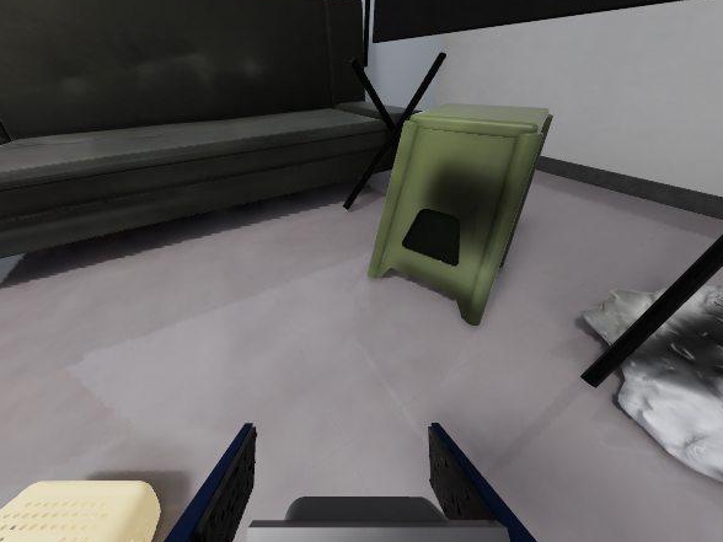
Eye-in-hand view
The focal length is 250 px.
Distance and direction, both horizontal and vertical, from the gripper's aim to the spot at pixel 381,493? Round it. Right: 7cm, down: 25cm.
hmm, the spot at pixel 101,532... left of my hand or right? Left.
How far ahead along the tool axis is the spot at pixel 101,532 from the TCP? Round it. 21cm.
What vertical correction in the tool frame aligns the tool tip with the spot at pixel 101,532? Round it. Down: 21cm.
If the gripper moves 70cm in the direction it points, is it still short of the spot at pixel 381,493, or not? No.
